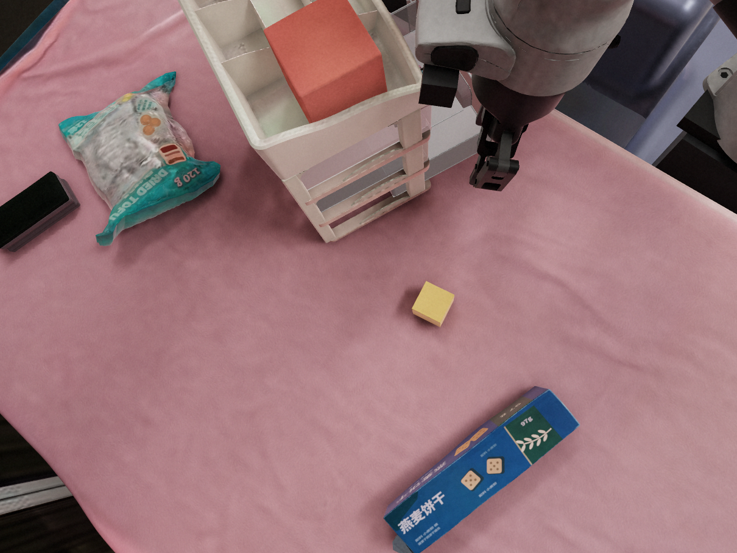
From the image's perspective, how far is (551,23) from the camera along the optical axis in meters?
0.293

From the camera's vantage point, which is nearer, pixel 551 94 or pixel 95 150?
pixel 551 94

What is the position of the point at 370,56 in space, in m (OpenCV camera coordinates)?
(0.001, -0.163, 0.377)

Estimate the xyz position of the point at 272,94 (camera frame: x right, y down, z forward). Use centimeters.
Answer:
(-8.7, -16.5, 46.2)

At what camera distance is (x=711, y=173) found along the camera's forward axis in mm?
614

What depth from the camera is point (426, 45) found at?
0.339 metres

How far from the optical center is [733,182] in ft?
1.968

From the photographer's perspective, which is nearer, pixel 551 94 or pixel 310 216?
pixel 551 94

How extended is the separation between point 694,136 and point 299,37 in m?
0.491

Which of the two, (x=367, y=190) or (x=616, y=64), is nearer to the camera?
(x=367, y=190)

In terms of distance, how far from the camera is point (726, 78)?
590mm

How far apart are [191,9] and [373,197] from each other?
0.806 feet

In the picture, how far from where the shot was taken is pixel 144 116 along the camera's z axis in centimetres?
65.7

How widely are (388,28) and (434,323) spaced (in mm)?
309

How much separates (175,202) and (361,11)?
33.4 centimetres

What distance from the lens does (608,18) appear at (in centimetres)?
29.1

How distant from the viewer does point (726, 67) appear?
591 millimetres
